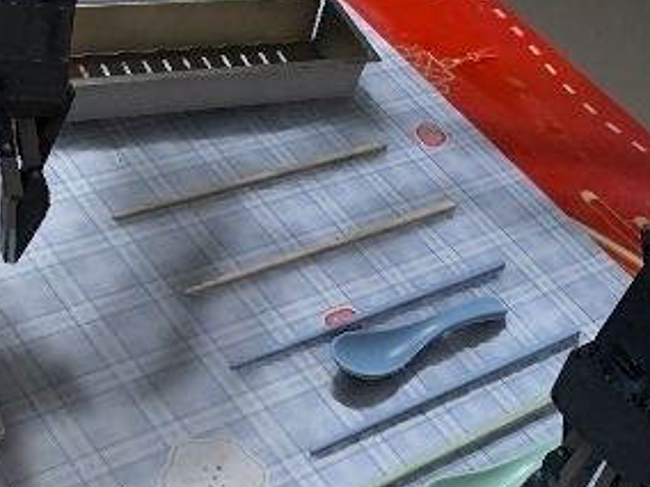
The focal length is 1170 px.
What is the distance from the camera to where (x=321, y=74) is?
92.3cm

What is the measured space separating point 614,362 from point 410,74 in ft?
1.635

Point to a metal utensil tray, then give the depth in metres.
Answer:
(156,90), 0.865 metres

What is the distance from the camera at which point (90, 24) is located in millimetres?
902

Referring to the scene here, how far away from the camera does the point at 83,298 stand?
2.412 ft

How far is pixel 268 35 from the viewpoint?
0.981 metres

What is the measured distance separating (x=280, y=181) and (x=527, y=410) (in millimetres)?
254

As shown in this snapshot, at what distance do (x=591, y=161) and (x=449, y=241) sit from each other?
7.38 inches

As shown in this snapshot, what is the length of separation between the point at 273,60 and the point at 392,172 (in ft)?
0.488

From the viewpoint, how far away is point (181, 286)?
76.0 cm

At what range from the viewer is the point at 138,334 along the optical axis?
28.43 inches

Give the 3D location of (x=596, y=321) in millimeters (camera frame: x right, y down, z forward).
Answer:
(193, 55, 821)

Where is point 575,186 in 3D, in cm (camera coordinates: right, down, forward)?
(20.2, -4.6, 93.7)

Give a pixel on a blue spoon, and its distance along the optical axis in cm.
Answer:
(403, 348), 75.1 cm

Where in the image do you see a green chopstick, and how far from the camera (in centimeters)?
(522, 414), 72.9 centimeters

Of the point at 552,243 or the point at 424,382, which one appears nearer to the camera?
the point at 424,382

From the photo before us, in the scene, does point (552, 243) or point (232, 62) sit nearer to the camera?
point (552, 243)

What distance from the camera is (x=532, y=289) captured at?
83.2 centimetres

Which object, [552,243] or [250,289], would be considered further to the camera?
[552,243]

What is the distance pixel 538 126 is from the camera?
988 mm
